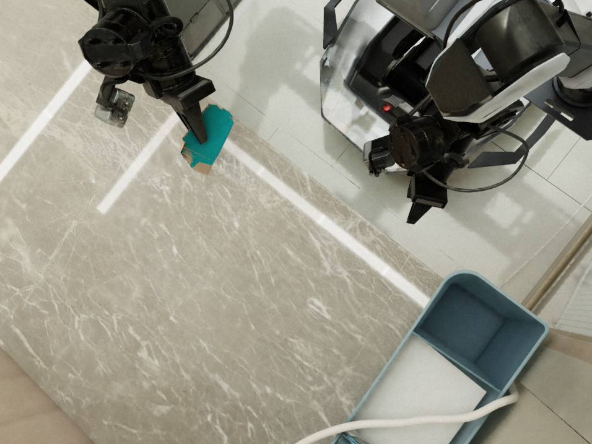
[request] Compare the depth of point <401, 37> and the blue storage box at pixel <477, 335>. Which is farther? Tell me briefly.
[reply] Point <401, 37> lies farther out.
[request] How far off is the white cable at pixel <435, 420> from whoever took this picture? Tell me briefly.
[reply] 64.8 centimeters.
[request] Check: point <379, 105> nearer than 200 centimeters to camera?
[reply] Yes
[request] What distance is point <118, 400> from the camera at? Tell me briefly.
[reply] Approximately 92.9 centimeters.
